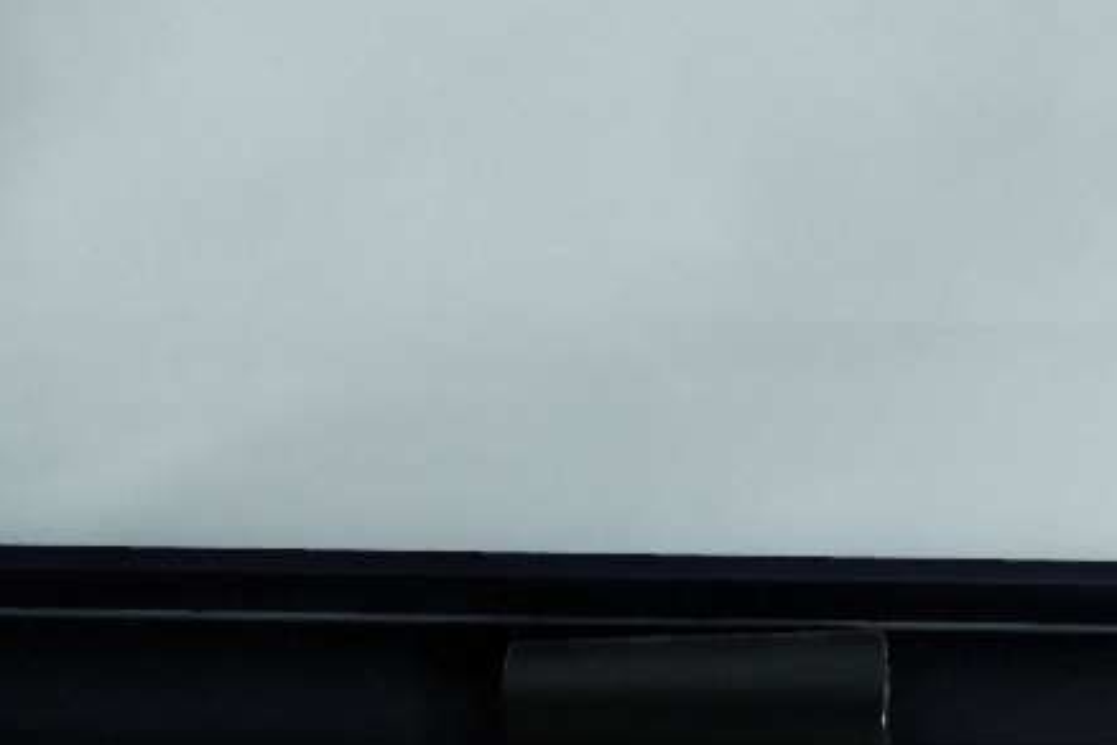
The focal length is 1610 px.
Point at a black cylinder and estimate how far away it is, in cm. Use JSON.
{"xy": [628, 685], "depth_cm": 15.4}
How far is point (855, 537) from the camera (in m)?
0.157
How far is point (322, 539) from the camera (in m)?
0.159
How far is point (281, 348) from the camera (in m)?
0.133
